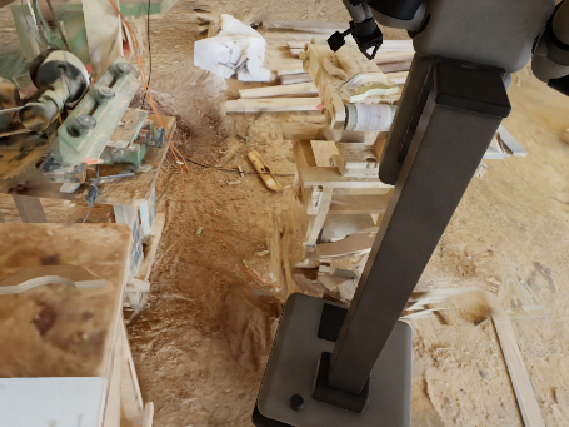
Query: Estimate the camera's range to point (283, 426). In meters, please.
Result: About 1.37 m.
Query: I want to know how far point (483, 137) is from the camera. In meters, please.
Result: About 0.70 m.
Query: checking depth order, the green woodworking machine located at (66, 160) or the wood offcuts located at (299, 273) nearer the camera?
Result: The green woodworking machine.
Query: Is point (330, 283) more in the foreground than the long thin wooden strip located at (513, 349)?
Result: Yes.
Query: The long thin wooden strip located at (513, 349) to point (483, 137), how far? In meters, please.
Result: About 1.44 m.
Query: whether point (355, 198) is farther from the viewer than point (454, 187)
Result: Yes.
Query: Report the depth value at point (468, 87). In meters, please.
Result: About 0.69 m.
